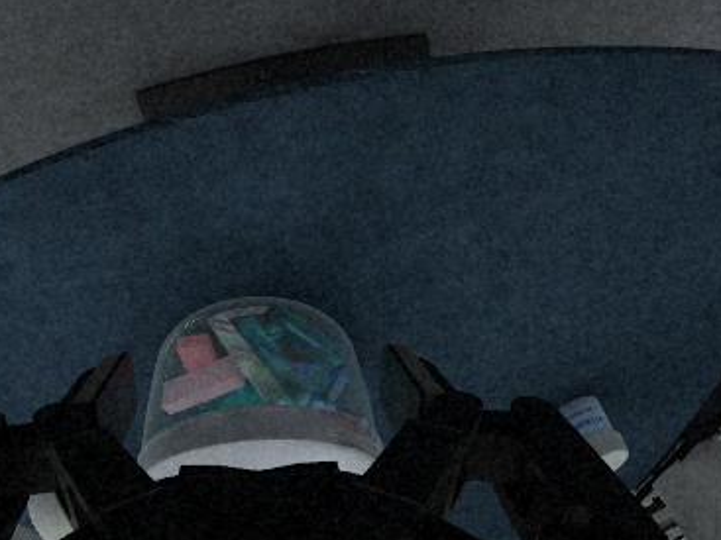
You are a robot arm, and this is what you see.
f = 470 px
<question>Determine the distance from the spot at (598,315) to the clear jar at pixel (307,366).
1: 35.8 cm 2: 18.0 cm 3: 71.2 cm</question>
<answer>2</answer>
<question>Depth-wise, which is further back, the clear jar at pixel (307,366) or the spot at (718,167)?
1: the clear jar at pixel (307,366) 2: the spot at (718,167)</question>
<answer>2</answer>
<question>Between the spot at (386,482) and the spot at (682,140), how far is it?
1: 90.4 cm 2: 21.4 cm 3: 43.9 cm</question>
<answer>2</answer>
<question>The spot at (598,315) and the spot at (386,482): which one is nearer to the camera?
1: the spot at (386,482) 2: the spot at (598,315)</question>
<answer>1</answer>
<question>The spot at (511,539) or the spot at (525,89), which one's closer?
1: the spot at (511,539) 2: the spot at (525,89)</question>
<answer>2</answer>
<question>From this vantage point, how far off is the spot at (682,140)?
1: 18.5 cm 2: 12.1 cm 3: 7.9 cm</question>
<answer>1</answer>
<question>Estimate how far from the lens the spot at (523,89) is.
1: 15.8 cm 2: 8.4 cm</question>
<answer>1</answer>
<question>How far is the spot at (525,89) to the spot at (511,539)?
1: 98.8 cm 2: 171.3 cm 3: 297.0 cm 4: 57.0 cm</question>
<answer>4</answer>
